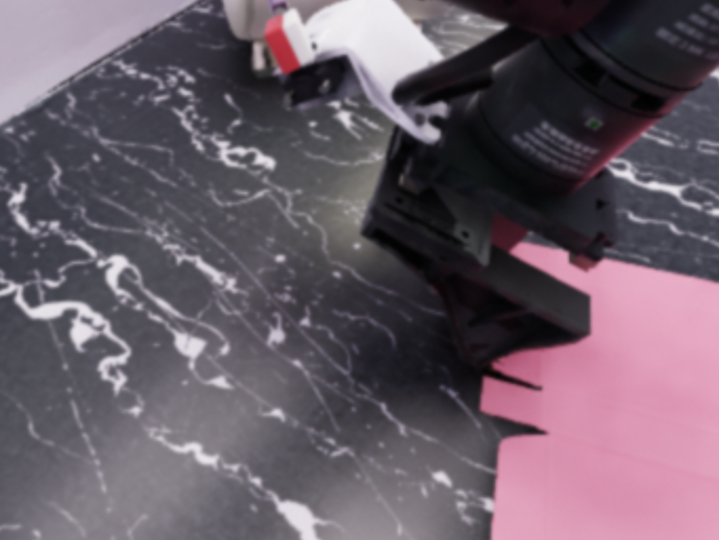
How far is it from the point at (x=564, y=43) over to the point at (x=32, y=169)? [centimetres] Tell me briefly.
Approximately 35.6 cm.
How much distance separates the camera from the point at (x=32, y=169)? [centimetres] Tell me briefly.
Roughly 41.5 cm.
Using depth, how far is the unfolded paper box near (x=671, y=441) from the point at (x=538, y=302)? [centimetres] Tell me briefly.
11.9 cm or so.
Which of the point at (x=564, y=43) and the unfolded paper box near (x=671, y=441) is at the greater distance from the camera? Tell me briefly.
The unfolded paper box near (x=671, y=441) sits farther back.
